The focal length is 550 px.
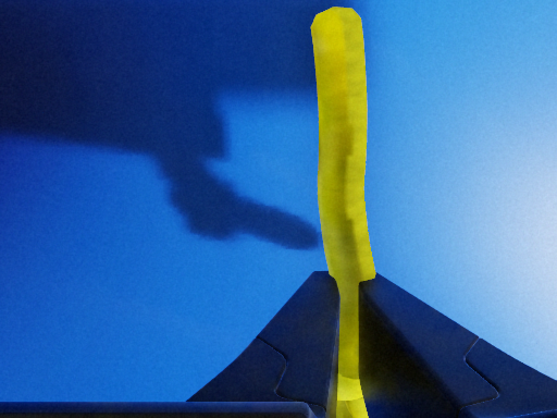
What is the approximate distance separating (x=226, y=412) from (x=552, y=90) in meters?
0.13

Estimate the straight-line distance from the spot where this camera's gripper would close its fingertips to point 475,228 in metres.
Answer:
0.06

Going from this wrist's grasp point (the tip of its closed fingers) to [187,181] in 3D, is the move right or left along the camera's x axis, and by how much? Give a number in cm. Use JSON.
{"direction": "left", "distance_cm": 3.5}

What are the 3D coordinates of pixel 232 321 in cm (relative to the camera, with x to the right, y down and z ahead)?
(-1.3, 3.2, 15.8)

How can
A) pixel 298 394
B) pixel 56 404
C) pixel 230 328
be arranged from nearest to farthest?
1. pixel 56 404
2. pixel 298 394
3. pixel 230 328

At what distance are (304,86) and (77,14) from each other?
0.06 m

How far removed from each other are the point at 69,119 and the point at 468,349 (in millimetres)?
110

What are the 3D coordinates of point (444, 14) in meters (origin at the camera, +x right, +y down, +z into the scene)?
(0.038, -0.045, 0.127)

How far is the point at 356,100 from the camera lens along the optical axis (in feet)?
0.30

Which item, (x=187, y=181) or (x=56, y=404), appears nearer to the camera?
(x=56, y=404)

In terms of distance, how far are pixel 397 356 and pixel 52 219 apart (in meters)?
0.11

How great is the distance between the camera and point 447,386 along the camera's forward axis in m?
0.06

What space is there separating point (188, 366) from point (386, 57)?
0.338ft

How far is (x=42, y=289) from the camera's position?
15.5 centimetres

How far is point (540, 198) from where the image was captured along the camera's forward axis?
0.14 metres

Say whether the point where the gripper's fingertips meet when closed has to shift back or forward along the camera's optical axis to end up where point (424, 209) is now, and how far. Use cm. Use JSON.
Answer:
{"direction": "forward", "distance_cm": 3.5}

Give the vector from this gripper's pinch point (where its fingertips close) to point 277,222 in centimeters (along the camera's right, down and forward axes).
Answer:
(-1.2, -1.4, 3.7)

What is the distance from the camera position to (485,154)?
0.14m

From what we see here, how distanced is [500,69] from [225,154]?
70 millimetres

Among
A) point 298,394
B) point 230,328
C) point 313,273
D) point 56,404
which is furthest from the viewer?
point 230,328

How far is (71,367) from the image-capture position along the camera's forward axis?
16.4 centimetres

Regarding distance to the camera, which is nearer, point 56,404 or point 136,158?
point 56,404

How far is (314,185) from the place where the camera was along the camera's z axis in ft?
0.47

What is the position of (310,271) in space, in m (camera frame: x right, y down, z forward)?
(0.009, 0.017, 0.151)

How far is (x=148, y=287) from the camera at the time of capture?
0.15 m

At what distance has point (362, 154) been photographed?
0.309ft
